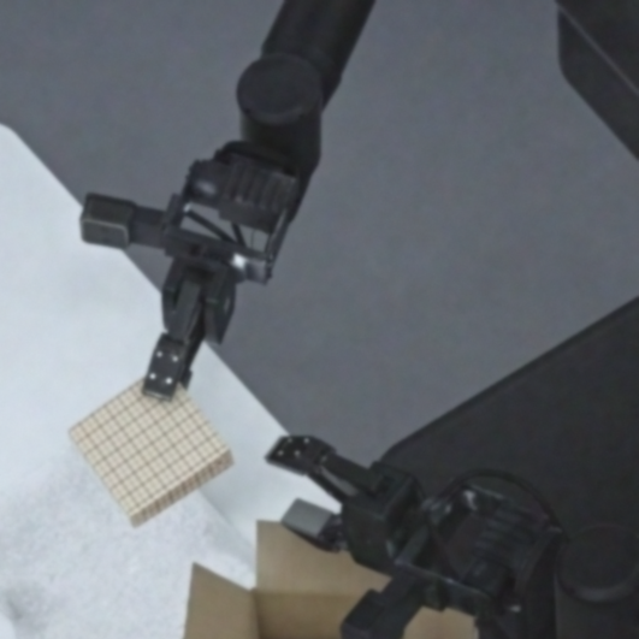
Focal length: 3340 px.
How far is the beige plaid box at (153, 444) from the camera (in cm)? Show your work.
Physical size: about 10.7 cm
Opposite edges: (100, 483), (201, 411)
Size in pixels = sqrt((201 - 100)^2 + (483 - 411)^2) = 124 px
Distance = focal length * physical size / size in pixels = 3340 * 10.7 / 124 = 288.2 cm
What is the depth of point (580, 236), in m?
4.179
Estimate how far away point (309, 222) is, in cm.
421.0
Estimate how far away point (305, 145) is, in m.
3.001
